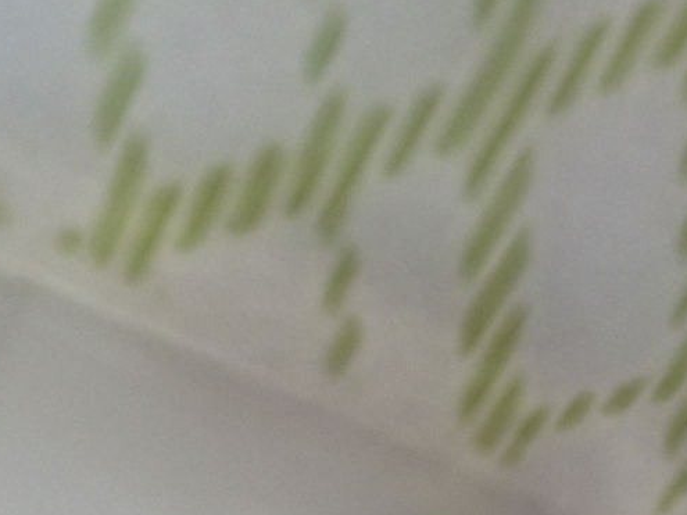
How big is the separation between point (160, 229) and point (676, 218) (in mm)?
48

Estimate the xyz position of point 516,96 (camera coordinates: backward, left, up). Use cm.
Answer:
(-9.0, -1.5, 1.4)

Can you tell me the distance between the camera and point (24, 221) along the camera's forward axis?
95mm

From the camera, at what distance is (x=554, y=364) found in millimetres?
101

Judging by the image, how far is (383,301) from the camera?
9.9cm

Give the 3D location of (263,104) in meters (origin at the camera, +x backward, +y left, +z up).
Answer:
(-0.091, 0.007, 0.013)

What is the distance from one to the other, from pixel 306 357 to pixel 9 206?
0.031 m

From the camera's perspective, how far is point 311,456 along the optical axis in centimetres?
10.8

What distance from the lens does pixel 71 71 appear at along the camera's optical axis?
0.090 metres

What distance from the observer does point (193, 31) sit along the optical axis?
0.090 m

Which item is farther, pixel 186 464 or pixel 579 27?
pixel 186 464

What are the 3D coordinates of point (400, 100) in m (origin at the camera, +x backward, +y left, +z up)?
(-0.090, -0.005, 0.014)

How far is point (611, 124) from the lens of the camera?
9.1 cm

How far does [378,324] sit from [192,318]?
1.8 cm

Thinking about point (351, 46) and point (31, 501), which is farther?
point (31, 501)

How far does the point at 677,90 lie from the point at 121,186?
0.051 meters

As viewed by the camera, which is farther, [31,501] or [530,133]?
[31,501]

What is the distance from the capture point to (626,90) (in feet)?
0.297

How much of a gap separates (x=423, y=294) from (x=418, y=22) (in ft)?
0.085

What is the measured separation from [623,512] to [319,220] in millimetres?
47

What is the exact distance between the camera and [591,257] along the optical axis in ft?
0.314
